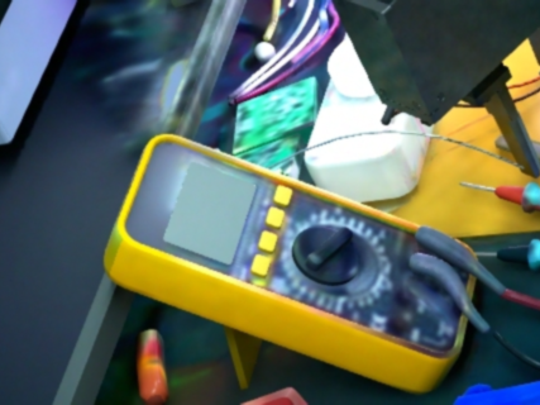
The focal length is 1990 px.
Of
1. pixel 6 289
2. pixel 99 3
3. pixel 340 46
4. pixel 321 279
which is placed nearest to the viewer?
pixel 321 279

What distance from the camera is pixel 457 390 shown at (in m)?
1.007

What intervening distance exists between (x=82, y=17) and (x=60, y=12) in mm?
50

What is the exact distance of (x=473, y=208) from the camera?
1101 millimetres

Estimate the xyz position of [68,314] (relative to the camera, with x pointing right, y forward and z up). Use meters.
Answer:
(-0.104, 1.035, -0.058)

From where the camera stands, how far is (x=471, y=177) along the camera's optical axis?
1.120 m

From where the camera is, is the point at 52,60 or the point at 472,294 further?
the point at 52,60

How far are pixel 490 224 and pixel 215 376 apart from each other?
6.72 inches

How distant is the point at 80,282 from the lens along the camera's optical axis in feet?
3.446

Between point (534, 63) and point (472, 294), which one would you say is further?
point (534, 63)

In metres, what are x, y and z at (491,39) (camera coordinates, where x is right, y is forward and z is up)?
(0.111, 1.001, 0.082)

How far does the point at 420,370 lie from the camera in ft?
3.266

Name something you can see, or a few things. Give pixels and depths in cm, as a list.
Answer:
- yellow multimeter (285, 280): 99.6 cm
- black meter lead wire (506, 344): 99.2 cm
- small orange-red cylinder (156, 381): 108.1 cm

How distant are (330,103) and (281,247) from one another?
17.7 cm

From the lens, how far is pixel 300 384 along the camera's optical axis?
1055mm

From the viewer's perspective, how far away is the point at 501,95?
1.034 m

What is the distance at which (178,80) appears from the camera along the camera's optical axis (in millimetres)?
1154

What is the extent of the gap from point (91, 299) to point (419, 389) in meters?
0.176
